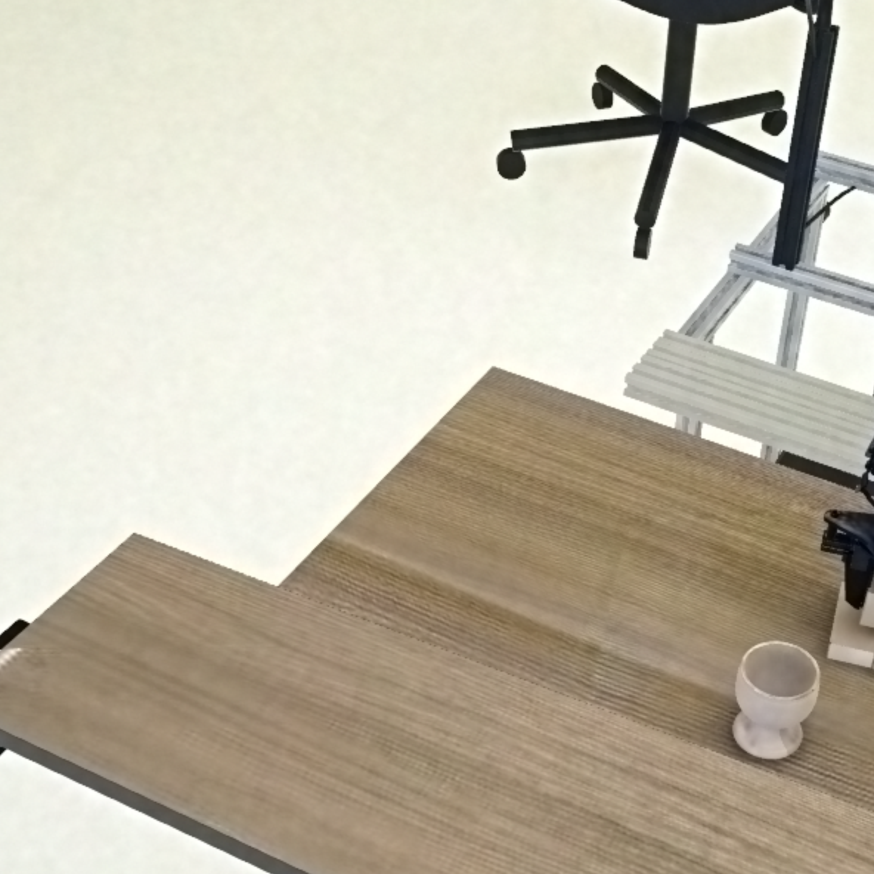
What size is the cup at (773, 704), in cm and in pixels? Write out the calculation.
Physical size ≈ 7.1 cm
Edges: (765, 758), (784, 642)
Size in the image = √((784 − 765)² + (758 − 642)²) = 118 px
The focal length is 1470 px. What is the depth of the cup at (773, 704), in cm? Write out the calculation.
Depth = focal length × physical size / size in the image = 1470 × 7.1 / 118 = 88.4 cm
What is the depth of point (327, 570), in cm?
97.8
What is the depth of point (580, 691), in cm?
91.6
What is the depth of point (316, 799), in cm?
67.5
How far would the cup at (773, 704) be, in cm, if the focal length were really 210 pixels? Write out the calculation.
Depth = focal length × physical size / size in the image = 210 × 7.1 / 118 = 12.6 cm
